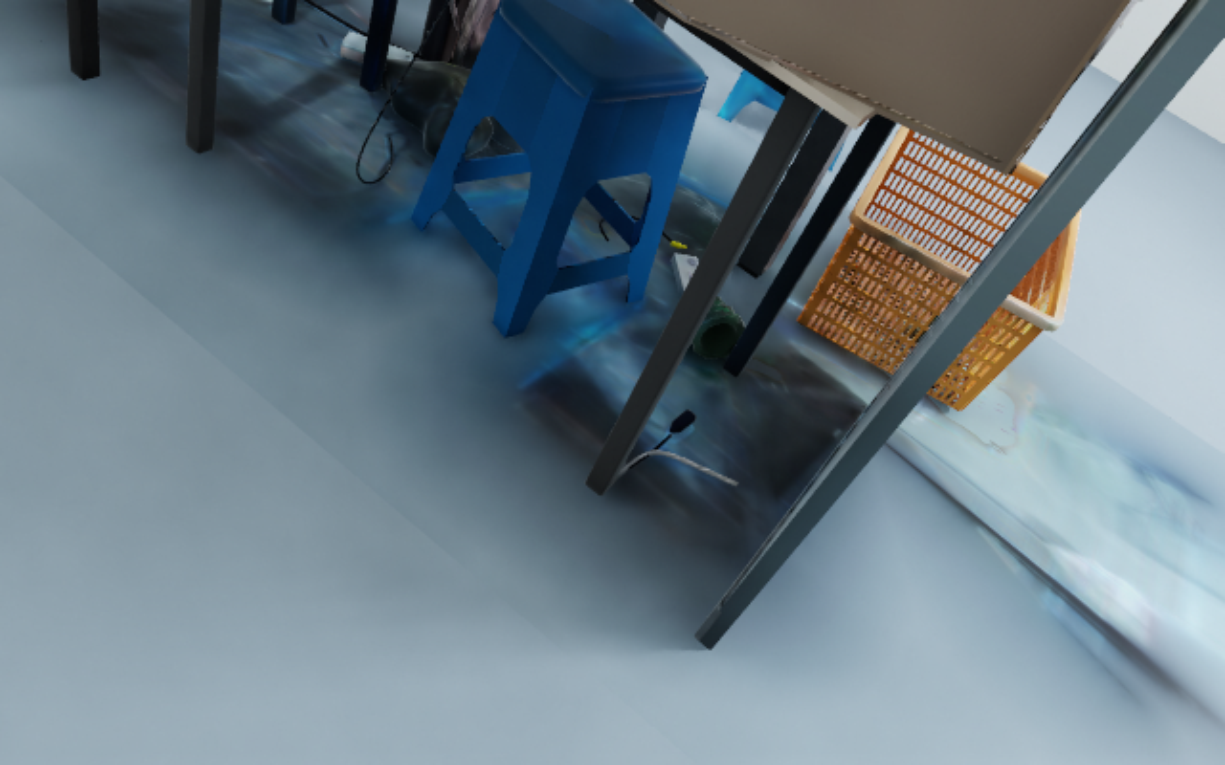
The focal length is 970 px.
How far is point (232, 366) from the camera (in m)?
1.384
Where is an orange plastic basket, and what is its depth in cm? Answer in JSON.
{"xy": [935, 264], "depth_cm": 167.4}
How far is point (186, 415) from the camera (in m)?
1.303
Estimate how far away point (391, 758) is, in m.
1.090
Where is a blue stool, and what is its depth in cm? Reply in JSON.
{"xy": [577, 123], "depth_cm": 138.0}
